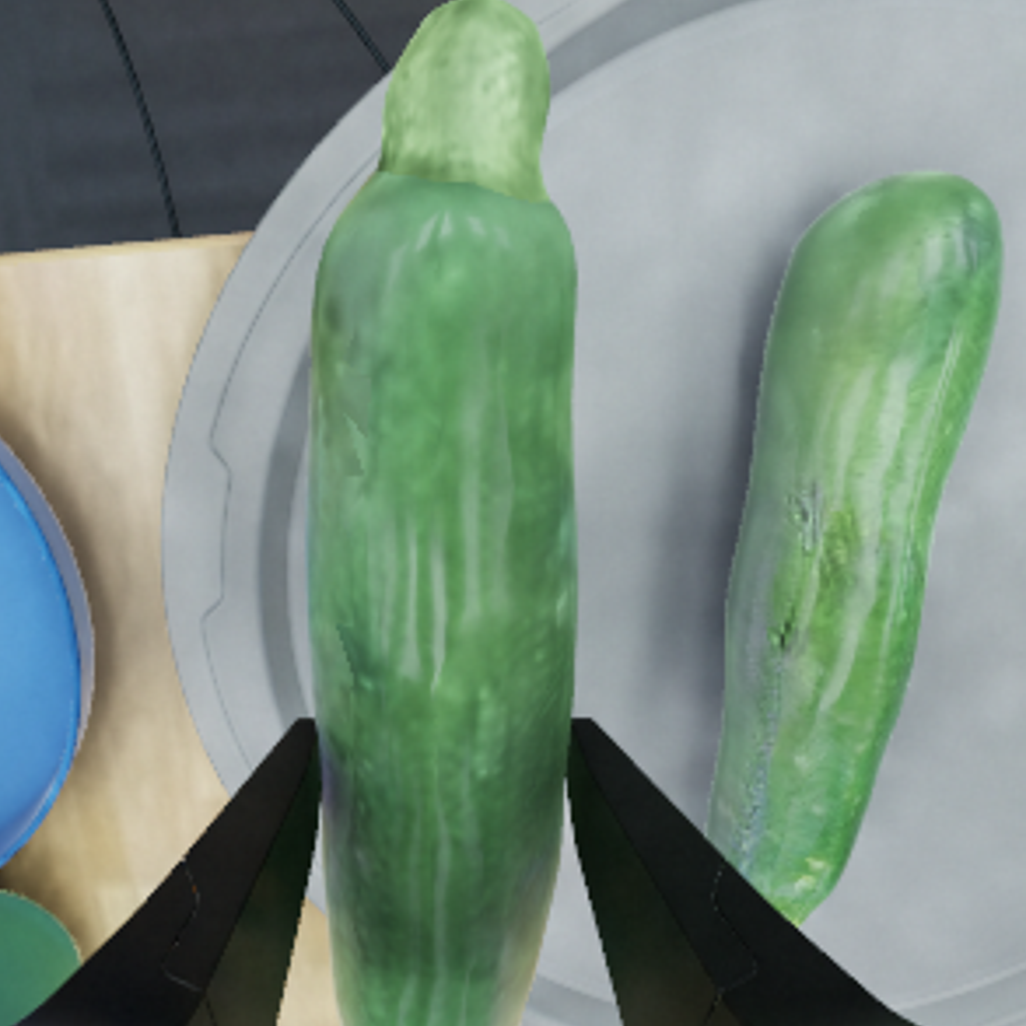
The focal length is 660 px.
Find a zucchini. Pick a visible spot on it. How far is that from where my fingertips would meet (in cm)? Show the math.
Where the fingertips would meet: pixel (432, 742), depth ≈ 11.8 cm
Zucchini: pixel (411, 295), depth ≈ 8.1 cm
Ahead = object depth - fingertip depth = 8.1 - 11.8 = -3.7 cm
Right of the fingertips ≈ -0.3 cm
Down from the fingertips ≈ -6.4 cm
Total distance = √(ahead² + right² + down²) = √((-3.7)² + (-0.3)² + (-6.4)²) = 7.4 cm
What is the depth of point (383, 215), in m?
0.08
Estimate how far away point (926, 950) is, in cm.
21.1
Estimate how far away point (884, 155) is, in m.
0.16
